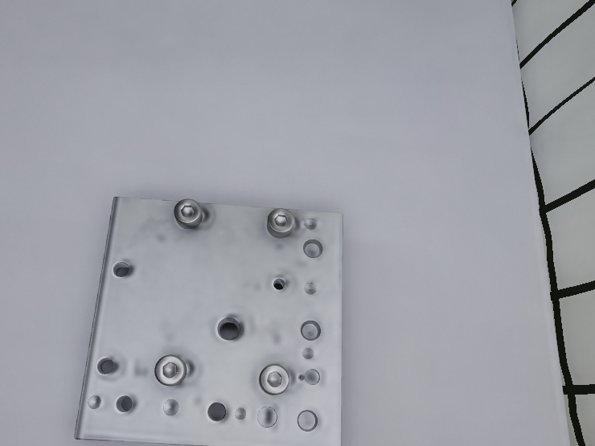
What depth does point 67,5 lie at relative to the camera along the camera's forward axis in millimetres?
314

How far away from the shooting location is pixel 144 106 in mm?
293

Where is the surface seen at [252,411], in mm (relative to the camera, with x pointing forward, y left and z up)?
(203, 20, -84)

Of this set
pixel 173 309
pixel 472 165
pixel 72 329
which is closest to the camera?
pixel 173 309

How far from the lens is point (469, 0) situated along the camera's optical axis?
353 mm

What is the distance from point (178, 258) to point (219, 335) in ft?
0.140

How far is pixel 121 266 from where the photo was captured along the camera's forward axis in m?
0.226

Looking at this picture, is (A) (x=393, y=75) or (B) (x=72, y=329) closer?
(B) (x=72, y=329)

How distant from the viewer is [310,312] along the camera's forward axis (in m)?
0.223

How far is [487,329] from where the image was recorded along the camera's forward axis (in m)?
0.267

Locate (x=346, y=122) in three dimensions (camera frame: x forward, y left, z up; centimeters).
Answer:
(30.5, -3.0, 6.3)

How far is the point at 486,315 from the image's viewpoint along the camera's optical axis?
27.0cm

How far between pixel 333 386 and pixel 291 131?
15.9 centimetres

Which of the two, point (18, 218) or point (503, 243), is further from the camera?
point (503, 243)

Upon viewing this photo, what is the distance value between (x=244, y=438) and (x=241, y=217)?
0.104m

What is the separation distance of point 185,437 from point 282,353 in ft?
0.185

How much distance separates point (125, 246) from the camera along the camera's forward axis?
224 millimetres
